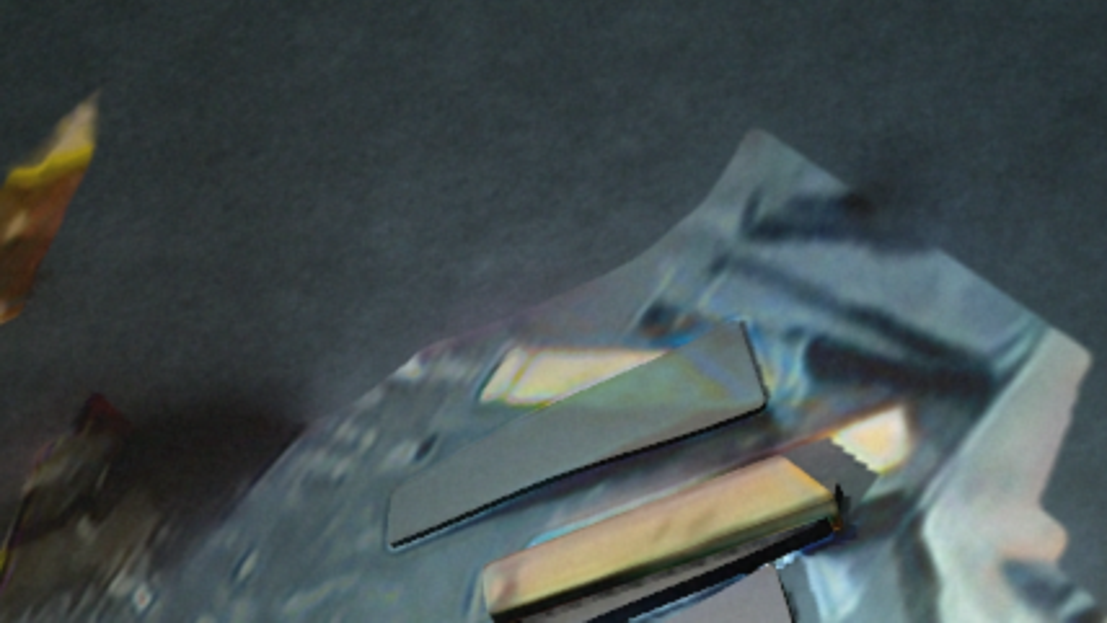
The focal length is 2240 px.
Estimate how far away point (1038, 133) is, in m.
0.835
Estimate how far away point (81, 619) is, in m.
0.815
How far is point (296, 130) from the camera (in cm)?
98.8
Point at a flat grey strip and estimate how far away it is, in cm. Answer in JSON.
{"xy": [508, 469], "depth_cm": 79.5}
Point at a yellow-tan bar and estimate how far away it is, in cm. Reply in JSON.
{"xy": [629, 557], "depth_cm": 73.0}
